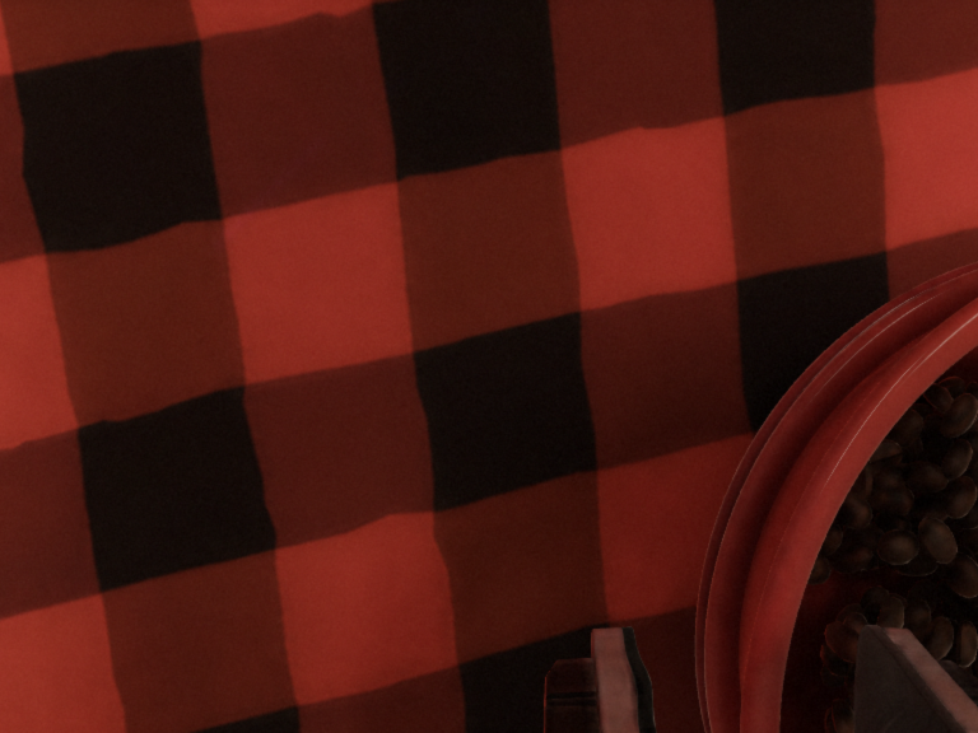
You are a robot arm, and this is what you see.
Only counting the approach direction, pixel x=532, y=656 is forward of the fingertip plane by 99 mm.
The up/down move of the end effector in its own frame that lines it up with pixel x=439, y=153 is 87 mm up.
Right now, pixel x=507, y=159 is 140 mm from the gripper tips.
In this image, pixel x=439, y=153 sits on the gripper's left.
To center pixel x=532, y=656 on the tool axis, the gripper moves 35 mm to the left and 40 mm down.
